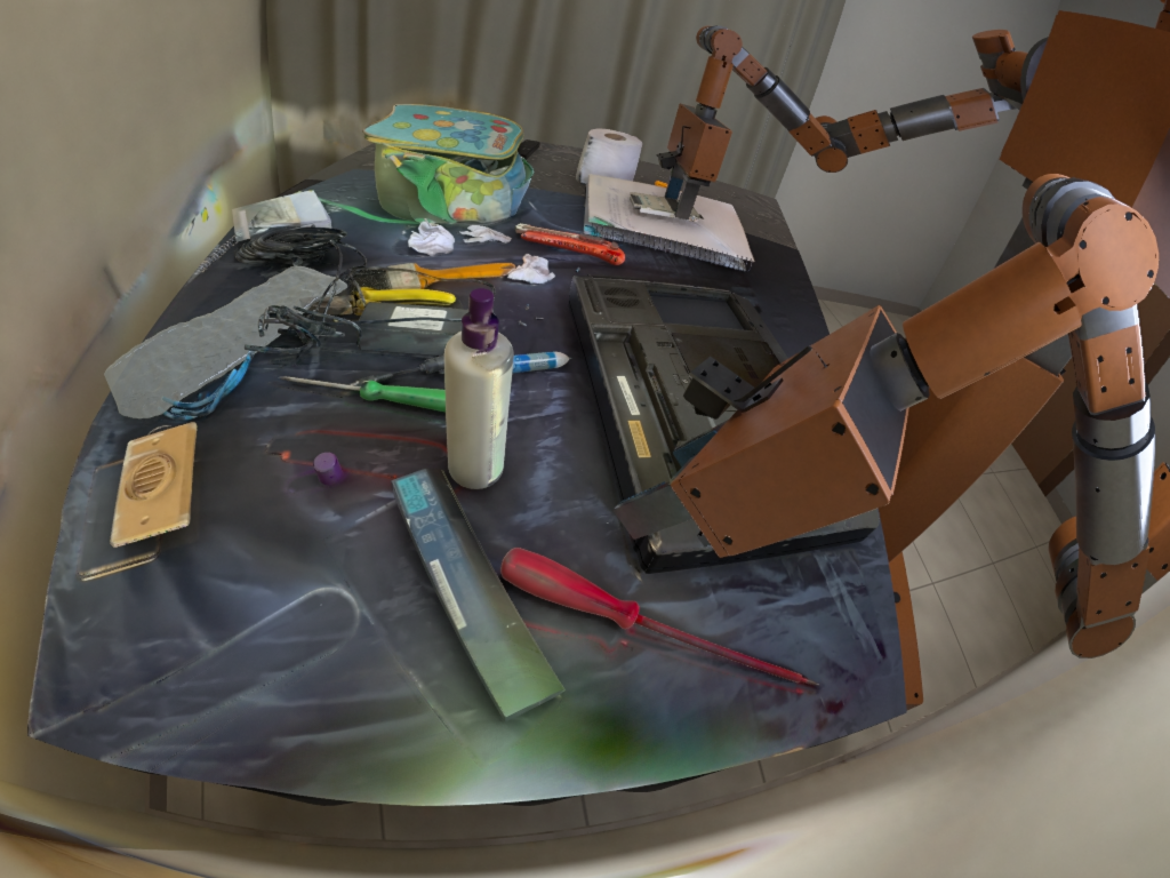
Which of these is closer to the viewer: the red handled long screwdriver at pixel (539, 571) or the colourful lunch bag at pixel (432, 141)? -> the red handled long screwdriver
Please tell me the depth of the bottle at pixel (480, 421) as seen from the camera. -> ~348 mm
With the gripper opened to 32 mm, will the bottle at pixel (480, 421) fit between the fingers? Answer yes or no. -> no
